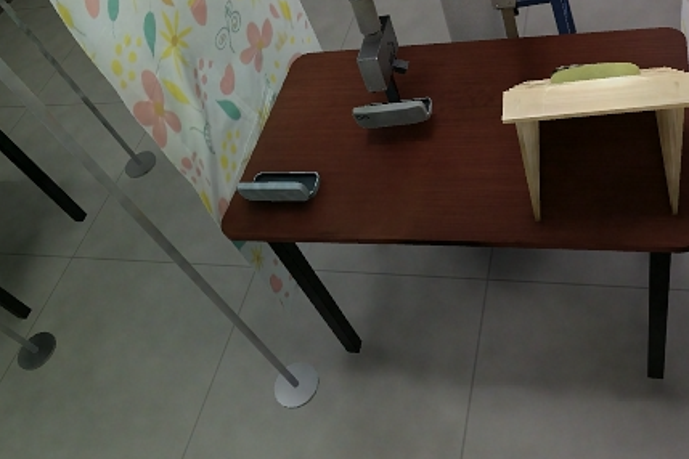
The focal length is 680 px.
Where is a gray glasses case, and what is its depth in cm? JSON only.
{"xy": [410, 111], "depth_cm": 145.0}
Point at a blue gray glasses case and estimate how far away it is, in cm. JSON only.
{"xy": [294, 185], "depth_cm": 144.0}
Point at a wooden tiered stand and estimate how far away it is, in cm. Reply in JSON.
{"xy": [672, 90], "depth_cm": 105.6}
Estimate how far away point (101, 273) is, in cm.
255.5
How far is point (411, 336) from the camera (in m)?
2.053
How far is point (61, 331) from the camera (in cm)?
242.3
